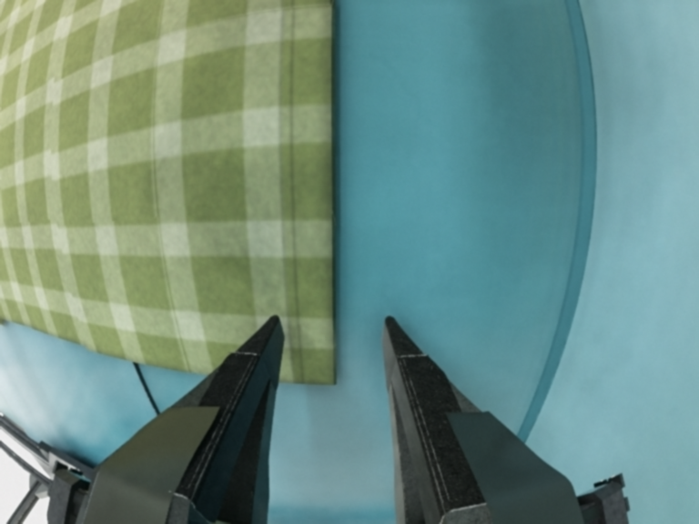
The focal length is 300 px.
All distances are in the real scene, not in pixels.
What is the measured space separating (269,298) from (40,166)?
151 mm

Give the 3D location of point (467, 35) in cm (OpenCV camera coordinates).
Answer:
(4.6, -8.8, 8.8)

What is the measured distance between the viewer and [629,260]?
0.253 ft

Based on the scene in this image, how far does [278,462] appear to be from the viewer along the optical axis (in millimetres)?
157

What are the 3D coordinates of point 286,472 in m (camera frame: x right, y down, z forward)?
(-0.041, 0.138, 0.161)

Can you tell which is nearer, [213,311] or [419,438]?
[419,438]

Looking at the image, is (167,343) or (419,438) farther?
(167,343)

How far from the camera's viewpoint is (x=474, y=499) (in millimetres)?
38

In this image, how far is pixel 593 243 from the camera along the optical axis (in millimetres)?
91

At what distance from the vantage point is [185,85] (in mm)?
90

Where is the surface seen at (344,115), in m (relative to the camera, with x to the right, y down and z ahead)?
(-0.002, -0.053, 0.100)

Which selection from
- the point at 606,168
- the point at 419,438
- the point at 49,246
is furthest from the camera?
the point at 49,246

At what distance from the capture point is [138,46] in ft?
0.270

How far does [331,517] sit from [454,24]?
32.0 centimetres

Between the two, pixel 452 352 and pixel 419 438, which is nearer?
pixel 419 438

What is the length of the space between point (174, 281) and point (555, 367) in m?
0.174

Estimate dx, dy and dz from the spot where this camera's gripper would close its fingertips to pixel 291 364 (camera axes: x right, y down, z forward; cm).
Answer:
(-1.9, 2.1, 1.7)

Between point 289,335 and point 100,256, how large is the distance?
101mm

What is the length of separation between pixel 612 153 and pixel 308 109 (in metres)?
0.114

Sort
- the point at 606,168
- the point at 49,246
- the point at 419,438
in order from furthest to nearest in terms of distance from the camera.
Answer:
the point at 49,246
the point at 606,168
the point at 419,438

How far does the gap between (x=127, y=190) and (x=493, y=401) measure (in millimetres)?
201

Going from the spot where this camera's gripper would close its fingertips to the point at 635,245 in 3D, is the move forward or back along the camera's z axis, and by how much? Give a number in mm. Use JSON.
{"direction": "back", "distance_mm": 35}

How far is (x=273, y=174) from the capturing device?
0.332 ft

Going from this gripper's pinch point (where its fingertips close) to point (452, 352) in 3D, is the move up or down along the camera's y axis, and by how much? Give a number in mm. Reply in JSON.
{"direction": "down", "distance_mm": 18}

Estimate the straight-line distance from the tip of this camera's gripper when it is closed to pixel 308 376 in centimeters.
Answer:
3.5

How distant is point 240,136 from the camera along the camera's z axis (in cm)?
9.7

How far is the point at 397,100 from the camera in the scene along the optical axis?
0.098 m
